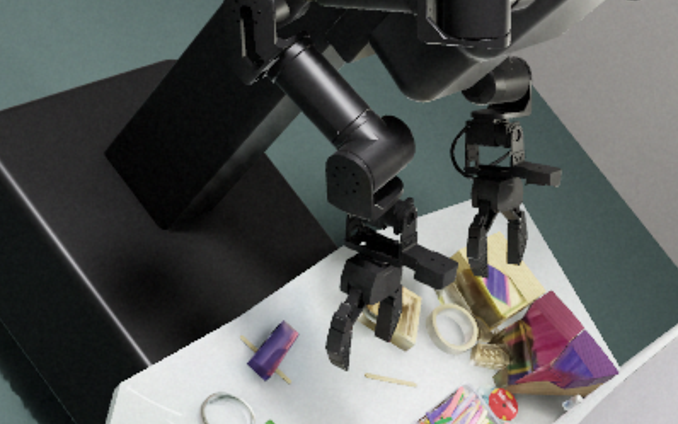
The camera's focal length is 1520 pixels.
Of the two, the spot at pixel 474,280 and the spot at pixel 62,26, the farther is the spot at pixel 62,26.
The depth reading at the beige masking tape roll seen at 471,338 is two hundred seventy-two centimetres.
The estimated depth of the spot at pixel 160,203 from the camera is two hundred sixty-two centimetres.
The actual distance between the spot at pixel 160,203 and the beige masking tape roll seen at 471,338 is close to sixty centimetres.
